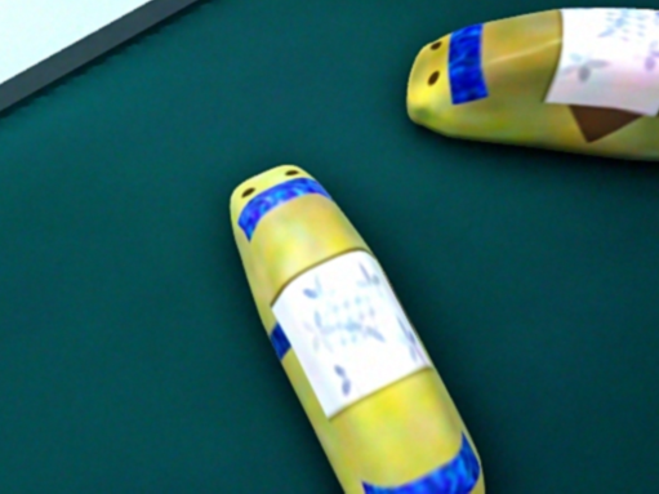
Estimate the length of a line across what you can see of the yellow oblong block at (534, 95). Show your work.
Physical size ≈ 3.5 cm
Opposite edges: (534, 13), (534, 147)
Apparent size = 147 − 13 = 134 px
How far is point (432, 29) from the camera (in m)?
0.188
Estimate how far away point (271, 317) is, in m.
0.135
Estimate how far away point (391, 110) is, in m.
0.177
